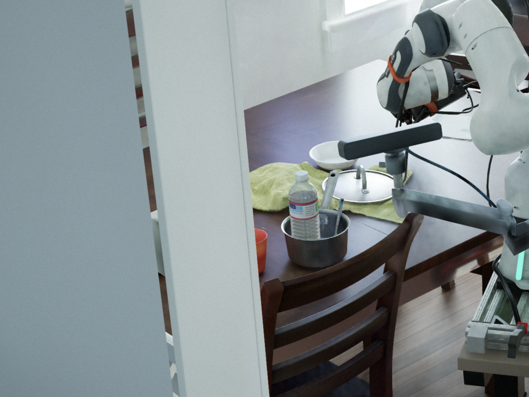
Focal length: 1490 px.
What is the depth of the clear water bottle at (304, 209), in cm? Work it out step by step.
Real size ≈ 6.4 cm
Endpoints: (289, 211), (318, 209)
Apparent size = √((318 - 289)² + (211 - 209)²) = 29 px
Distance = focal length × real size / apparent size = 1490 × 6.4 / 29 = 328.8 cm
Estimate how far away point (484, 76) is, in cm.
298.2
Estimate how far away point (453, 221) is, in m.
2.44
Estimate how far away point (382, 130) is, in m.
3.98
